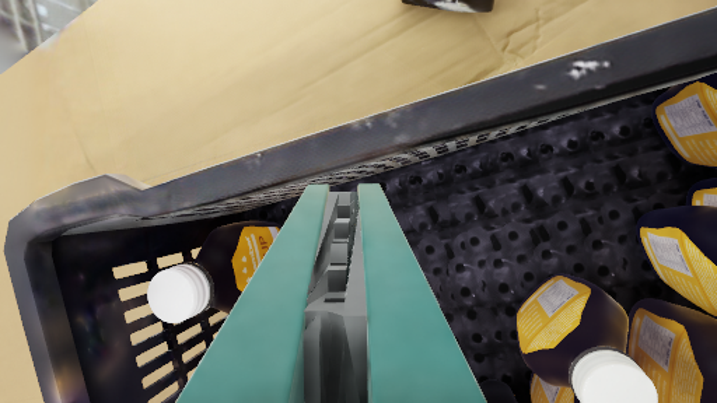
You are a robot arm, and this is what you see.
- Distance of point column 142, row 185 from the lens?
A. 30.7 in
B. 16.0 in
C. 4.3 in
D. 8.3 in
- D
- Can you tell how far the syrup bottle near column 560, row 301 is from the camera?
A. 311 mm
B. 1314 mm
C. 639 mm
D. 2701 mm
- A
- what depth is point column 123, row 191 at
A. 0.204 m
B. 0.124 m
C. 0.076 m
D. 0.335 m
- A
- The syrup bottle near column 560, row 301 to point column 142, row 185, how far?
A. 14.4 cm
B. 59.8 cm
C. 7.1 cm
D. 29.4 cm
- D
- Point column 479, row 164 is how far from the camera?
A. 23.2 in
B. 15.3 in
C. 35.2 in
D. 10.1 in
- B
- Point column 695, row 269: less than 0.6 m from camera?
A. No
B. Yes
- B
